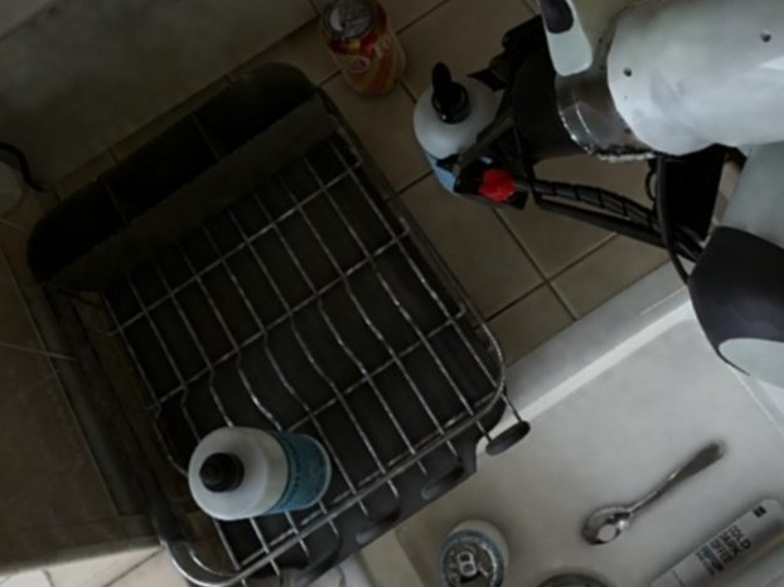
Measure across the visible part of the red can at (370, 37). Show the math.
Real size ≈ 6.3 cm
Edge pixels: (332, 56), (391, 27)
Size in pixels = √((391 − 332)² + (56 − 27)²) = 66 px
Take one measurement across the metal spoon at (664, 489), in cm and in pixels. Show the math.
Real size ≈ 17.2 cm
Edge pixels: (582, 539), (724, 454)
Size in pixels = √((724 − 582)² + (539 − 454)²) = 165 px
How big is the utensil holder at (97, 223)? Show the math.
Real size ≈ 30.9 cm
Edge pixels: (34, 280), (313, 86)
Size in pixels = √((313 − 34)² + (280 − 86)²) = 340 px
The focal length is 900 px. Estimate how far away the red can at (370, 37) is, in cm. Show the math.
Distance = focal length × real size ÷ size in pixels = 900 × 6.3 ÷ 66 = 85.9 cm
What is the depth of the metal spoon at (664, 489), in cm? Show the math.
Distance = focal length × real size ÷ size in pixels = 900 × 17.2 ÷ 165 = 93.8 cm
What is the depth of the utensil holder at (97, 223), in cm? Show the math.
Distance = focal length × real size ÷ size in pixels = 900 × 30.9 ÷ 340 = 81.8 cm
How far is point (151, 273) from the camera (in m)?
0.91
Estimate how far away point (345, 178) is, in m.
0.89
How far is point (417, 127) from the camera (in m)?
0.68
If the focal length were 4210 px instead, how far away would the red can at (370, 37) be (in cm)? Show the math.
Distance = focal length × real size ÷ size in pixels = 4210 × 6.3 ÷ 66 = 401.9 cm
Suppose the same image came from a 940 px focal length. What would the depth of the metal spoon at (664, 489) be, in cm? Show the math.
Distance = focal length × real size ÷ size in pixels = 940 × 17.2 ÷ 165 = 98.0 cm
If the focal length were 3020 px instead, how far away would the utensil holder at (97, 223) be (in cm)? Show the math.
Distance = focal length × real size ÷ size in pixels = 3020 × 30.9 ÷ 340 = 274.5 cm
